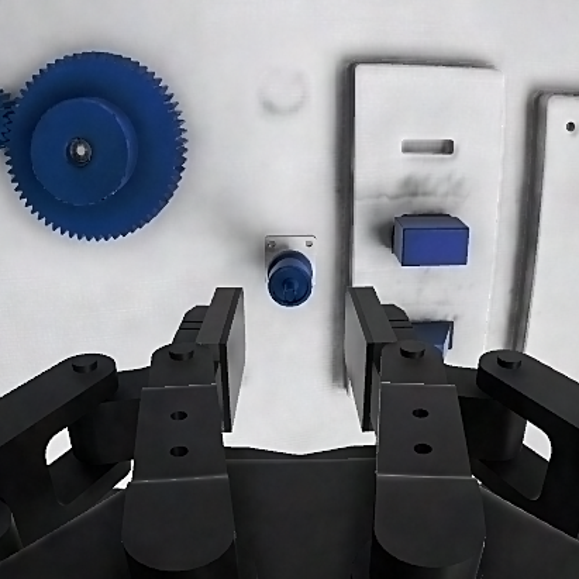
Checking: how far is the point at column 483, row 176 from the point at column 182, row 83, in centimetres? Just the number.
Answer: 10.3
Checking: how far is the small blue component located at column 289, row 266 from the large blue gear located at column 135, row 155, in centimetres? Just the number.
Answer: 5.9
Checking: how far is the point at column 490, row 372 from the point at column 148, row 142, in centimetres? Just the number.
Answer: 12.6
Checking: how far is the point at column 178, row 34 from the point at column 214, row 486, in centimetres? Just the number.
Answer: 15.5
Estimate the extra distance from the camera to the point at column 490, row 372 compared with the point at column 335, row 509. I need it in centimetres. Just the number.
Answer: 3.1
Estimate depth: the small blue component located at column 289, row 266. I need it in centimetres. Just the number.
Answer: 17.7
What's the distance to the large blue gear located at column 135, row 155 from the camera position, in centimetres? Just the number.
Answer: 17.8
